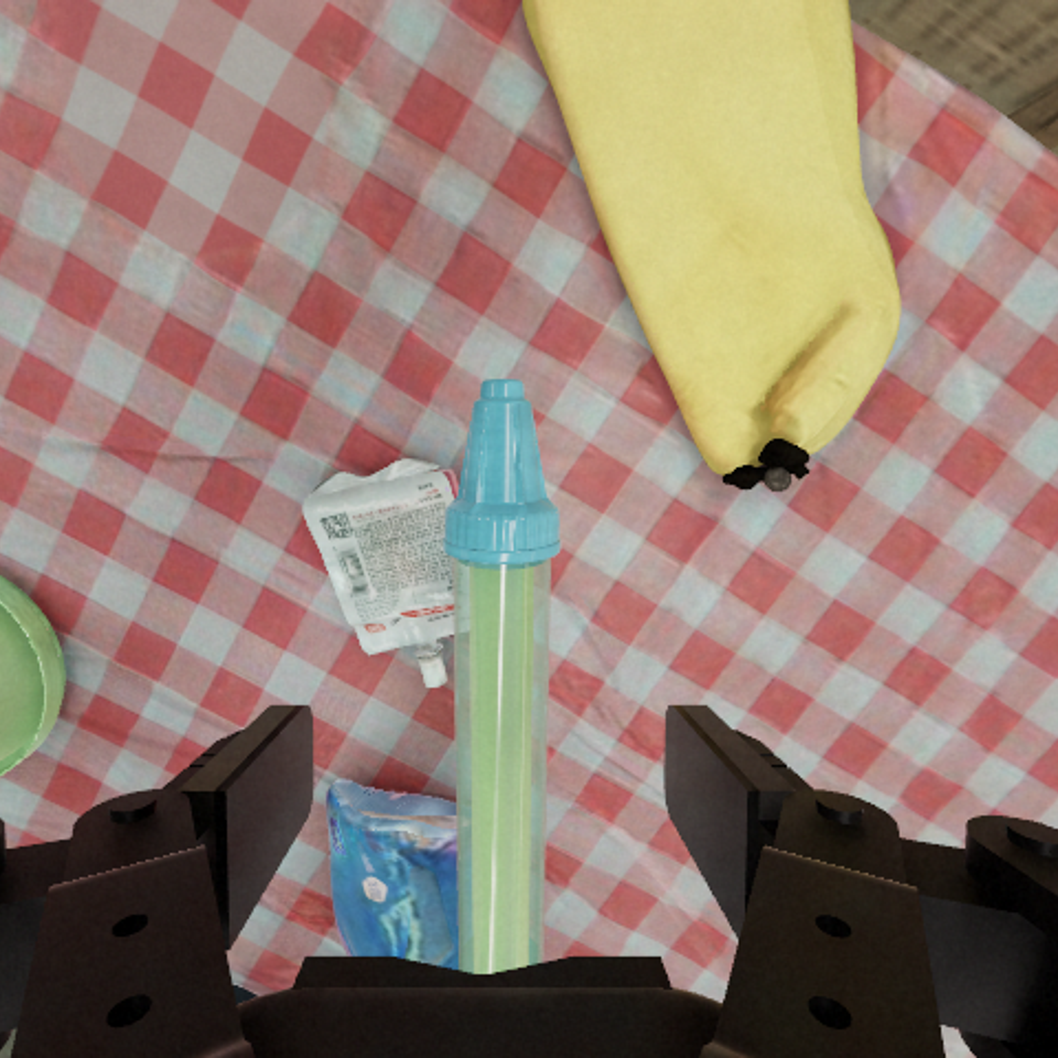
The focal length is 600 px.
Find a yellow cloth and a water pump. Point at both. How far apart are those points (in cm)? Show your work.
Yellow cloth: pixel (761, 294), depth ≈ 31.6 cm
Water pump: pixel (499, 920), depth ≈ 17.0 cm
Offset in the image plane ≈ 27.2 cm
Depth offset = 31.6 - 17.0 = 14.6 cm
Total distance = √(offset in the image plane² + depth offset²) = √(27.2² + 14.6²) = 30.9 cm
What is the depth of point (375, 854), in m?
0.36
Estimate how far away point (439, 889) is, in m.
0.37
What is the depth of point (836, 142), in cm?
30.4
